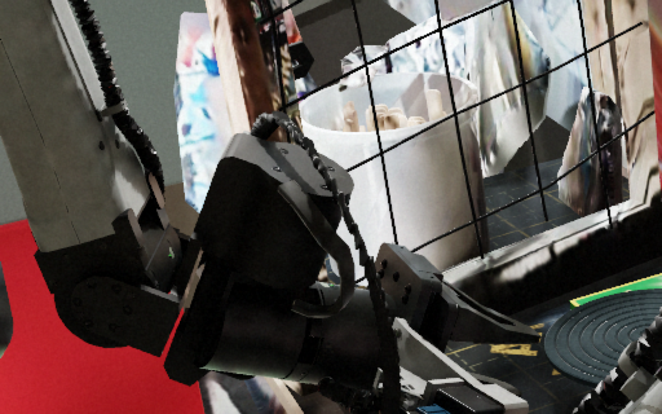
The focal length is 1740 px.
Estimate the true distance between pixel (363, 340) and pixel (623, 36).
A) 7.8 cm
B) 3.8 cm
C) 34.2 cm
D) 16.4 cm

C

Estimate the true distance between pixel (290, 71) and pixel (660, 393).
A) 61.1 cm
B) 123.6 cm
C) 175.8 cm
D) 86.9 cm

A

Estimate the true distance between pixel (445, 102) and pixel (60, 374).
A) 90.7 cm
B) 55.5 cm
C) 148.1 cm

C

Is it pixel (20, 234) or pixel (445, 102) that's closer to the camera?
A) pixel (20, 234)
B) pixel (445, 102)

B

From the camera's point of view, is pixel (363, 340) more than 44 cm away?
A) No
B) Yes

B

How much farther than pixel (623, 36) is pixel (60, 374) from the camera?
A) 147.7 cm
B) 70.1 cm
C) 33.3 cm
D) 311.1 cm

A

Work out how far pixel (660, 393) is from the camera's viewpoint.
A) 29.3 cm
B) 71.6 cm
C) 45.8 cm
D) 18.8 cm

C

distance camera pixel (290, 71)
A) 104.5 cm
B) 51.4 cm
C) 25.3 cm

A

